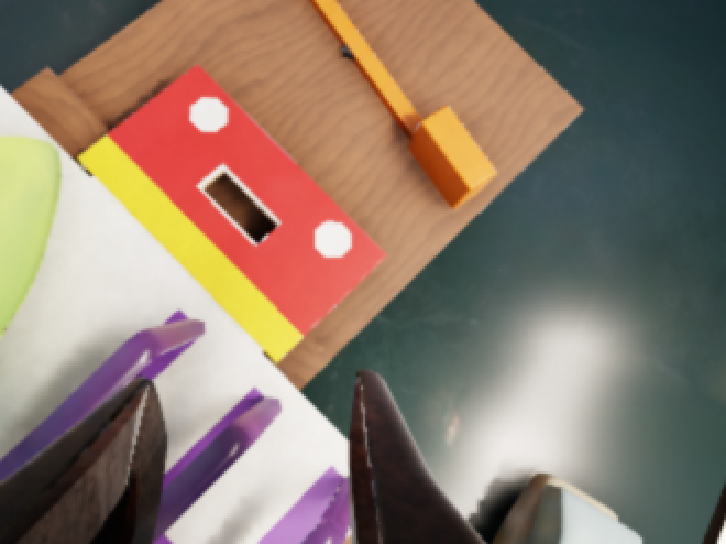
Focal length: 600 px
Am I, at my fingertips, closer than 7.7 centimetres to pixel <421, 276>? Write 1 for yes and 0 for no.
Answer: 0
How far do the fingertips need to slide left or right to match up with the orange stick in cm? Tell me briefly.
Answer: About 5.1 centimetres to the right, I think.
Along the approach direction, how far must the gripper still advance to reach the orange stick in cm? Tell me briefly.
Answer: 11.0 centimetres in the pointing direction.
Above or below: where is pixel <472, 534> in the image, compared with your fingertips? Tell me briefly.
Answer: Pixel <472, 534> appears below the fingertips in the image.
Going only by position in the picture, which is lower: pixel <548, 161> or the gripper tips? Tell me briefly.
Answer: The gripper tips are lower in the picture.
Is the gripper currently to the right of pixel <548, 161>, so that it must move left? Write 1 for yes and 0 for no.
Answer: 0
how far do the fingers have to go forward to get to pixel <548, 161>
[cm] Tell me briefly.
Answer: That'd be 20.8 centimetres.
